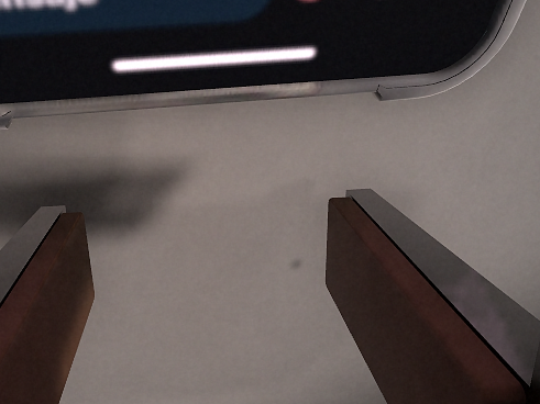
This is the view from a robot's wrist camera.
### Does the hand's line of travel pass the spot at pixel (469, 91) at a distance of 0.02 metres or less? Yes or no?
no

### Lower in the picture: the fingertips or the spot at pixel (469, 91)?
the fingertips

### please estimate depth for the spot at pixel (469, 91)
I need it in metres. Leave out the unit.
0.090

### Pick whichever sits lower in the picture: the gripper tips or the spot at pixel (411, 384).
the spot at pixel (411, 384)

